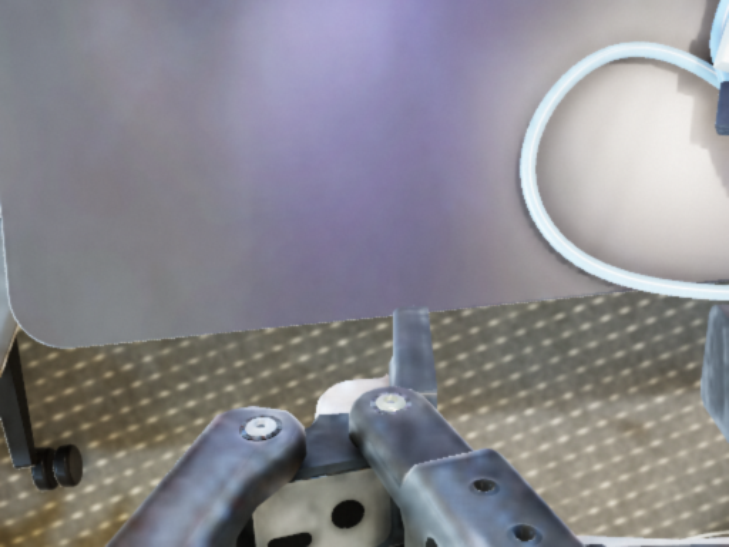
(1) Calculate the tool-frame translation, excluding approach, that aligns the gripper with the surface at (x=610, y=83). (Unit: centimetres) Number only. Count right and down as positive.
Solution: 5, -3
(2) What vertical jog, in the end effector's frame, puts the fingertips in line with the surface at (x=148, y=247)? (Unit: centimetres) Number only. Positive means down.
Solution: 3
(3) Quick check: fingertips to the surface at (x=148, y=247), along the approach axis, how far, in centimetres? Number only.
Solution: 15
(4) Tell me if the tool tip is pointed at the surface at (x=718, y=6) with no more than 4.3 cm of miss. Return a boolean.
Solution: False
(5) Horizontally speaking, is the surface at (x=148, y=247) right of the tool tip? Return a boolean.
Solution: False
